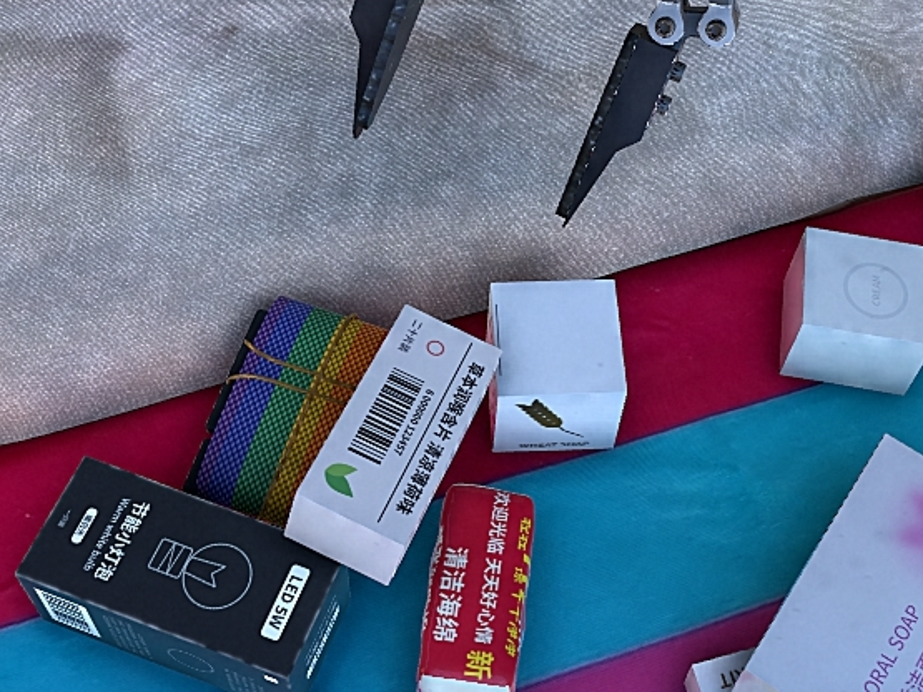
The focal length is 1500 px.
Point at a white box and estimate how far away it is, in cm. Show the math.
Location: (368, 523)
Edge pixels: (332, 558), (449, 324)
Apparent span = √((449 - 332)² + (558 - 324)²) = 262 px
Actual span ≈ 7.7 cm
Distance from the camera = focal length · actual span / apparent span = 1500 · 7.7 / 262 = 44.1 cm
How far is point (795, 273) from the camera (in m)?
0.52
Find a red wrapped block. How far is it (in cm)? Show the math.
Location: (468, 579)
Edge pixels: (429, 586), (526, 596)
Apparent span = √((526 - 429)² + (596 - 586)²) = 98 px
Actual span ≈ 2.8 cm
Distance from the camera = focal length · actual span / apparent span = 1500 · 2.8 / 98 = 42.9 cm
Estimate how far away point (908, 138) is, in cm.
57.4
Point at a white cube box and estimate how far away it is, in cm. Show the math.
Location: (552, 350)
Edge pixels: (553, 281), (559, 450)
Apparent span = √((559 - 553)² + (450 - 281)²) = 169 px
Actual span ≈ 5.6 cm
Distance from the camera = focal length · actual span / apparent span = 1500 · 5.6 / 169 = 49.7 cm
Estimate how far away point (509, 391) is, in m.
0.46
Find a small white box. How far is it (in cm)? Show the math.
Location: (860, 318)
Edge pixels: (846, 385), (871, 238)
Apparent span = √((871 - 846)² + (385 - 238)²) = 149 px
Actual span ≈ 5.1 cm
Distance from the camera = focal length · actual span / apparent span = 1500 · 5.1 / 149 = 51.3 cm
